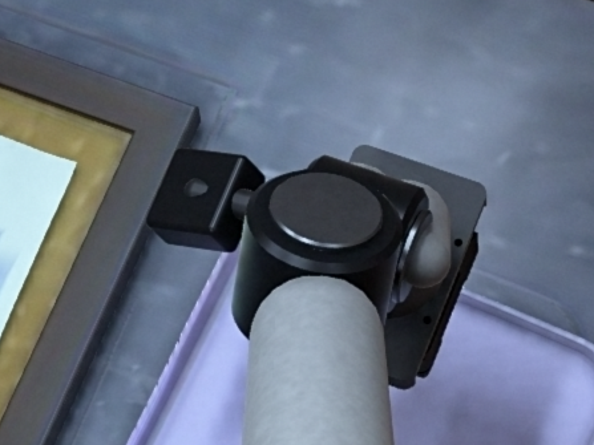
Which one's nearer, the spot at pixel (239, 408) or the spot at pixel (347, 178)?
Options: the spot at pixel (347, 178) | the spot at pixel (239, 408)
the spot at pixel (347, 178)
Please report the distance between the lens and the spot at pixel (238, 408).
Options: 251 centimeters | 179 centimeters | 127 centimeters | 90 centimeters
179 centimeters
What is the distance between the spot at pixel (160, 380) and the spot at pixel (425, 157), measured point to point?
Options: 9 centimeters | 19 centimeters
19 centimeters
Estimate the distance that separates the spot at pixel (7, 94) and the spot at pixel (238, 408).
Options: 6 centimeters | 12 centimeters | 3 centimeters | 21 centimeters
21 centimeters
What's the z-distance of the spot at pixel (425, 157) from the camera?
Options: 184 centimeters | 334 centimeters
184 centimeters
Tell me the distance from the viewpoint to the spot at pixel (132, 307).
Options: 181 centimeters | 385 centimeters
181 centimeters
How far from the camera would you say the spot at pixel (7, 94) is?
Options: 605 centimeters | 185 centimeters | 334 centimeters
185 centimeters
